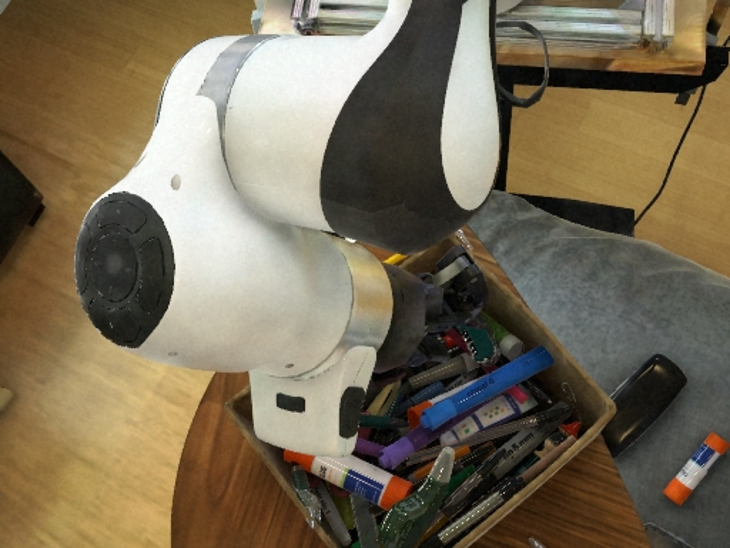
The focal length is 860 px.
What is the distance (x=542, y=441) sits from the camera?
70.8 centimetres

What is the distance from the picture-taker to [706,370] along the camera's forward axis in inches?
46.96

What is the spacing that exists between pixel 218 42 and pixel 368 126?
0.123 m

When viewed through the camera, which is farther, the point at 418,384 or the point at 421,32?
the point at 418,384

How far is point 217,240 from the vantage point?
1.283ft

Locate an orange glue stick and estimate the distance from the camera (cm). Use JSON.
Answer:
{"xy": [379, 481], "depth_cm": 66.5}

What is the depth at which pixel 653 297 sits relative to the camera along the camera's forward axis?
1257 mm

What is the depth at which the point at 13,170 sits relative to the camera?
6.030 feet

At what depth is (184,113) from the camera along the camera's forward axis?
1.353 ft

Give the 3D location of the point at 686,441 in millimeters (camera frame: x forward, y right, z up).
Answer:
(1164, 437, -227)

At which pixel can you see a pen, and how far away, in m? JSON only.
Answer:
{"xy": [455, 530], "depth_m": 0.663}

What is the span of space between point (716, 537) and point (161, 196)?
1005 mm

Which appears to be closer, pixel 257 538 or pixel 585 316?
pixel 257 538

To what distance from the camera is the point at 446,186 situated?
14.56 inches

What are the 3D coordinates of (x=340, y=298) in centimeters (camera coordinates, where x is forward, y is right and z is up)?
(46.5, -1.4, -1.4)

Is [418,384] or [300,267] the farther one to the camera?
[418,384]

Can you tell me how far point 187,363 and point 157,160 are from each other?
9.7cm

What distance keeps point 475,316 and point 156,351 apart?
317 mm

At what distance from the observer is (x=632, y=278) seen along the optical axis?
1.266 m
